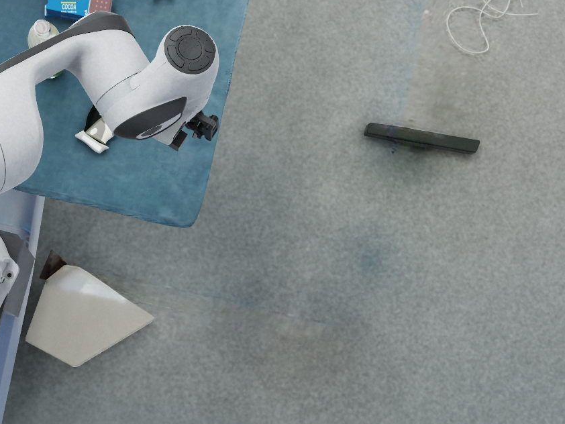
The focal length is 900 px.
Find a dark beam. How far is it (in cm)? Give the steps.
Pixel: (429, 137)
Endpoints: (365, 128), (477, 148)
Apparent span = sqrt((477 - 365)^2 + (148 - 128)^2) = 114 px
Real span ≈ 33.2 cm
Distance from the camera = focal length * real span / apparent span = 900 * 33.2 / 114 = 262.1 cm
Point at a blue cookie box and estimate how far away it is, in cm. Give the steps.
Pixel: (57, 3)
Endpoints: (47, 1), (111, 8)
Apparent span = sqrt((111 - 47)^2 + (8 - 1)^2) = 64 px
Real span ≈ 12.3 cm
Distance from the camera = focal length * real span / apparent span = 900 * 12.3 / 64 = 173.0 cm
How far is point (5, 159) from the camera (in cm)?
102.7
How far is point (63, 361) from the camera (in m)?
2.296
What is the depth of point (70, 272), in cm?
233.1
